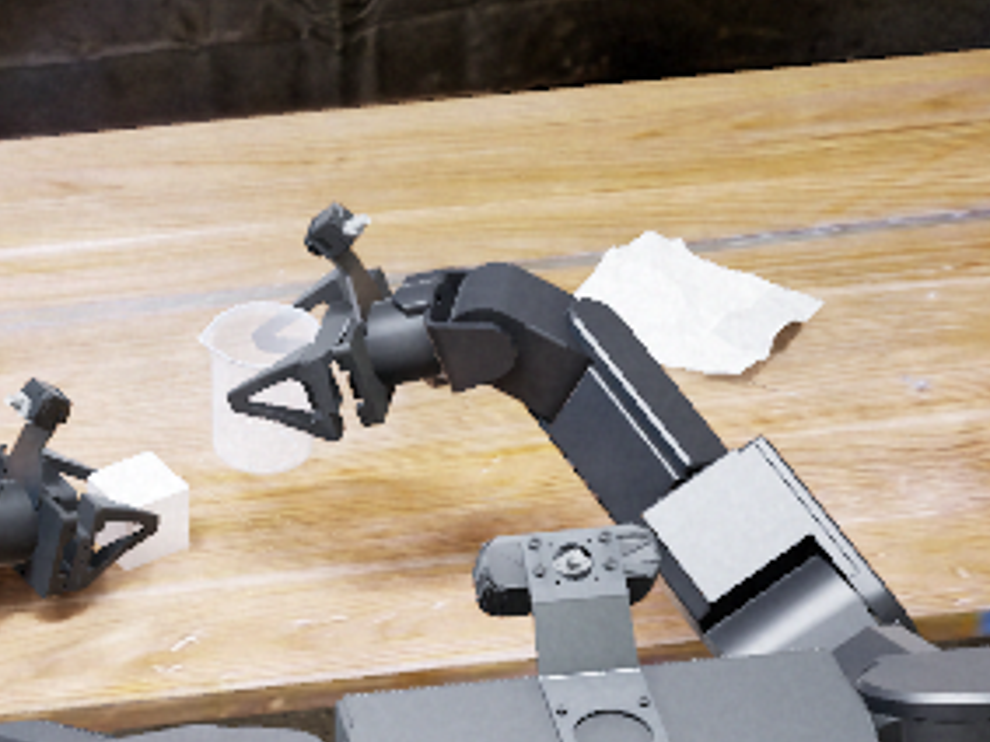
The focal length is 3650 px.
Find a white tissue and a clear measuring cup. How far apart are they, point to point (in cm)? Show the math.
White tissue: at (669, 316), depth ≈ 272.1 cm
Clear measuring cup: at (243, 446), depth ≈ 244.8 cm
Difference across the image ≈ 33.9 cm
Depth difference = 272.1 - 244.8 = 27.3 cm
Straight-line distance = √(difference across the image² + depth difference²) = √(33.9² + 27.3²) = 43.5 cm
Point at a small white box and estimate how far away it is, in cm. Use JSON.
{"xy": [155, 481], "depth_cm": 250.8}
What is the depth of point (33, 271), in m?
2.836
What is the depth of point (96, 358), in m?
2.731
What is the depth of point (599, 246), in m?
2.845
